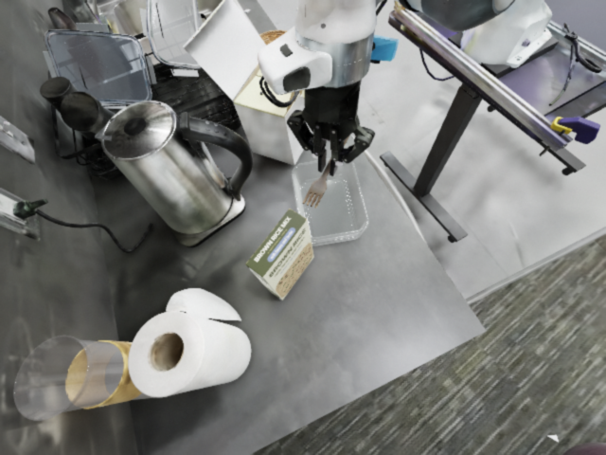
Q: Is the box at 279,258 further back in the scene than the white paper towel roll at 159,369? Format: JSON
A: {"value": true}
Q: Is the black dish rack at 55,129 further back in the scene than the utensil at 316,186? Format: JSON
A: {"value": true}
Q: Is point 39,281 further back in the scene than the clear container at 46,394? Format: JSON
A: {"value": true}
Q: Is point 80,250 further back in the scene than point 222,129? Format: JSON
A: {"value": true}
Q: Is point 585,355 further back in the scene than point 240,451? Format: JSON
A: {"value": true}
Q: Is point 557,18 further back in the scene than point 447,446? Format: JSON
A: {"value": false}
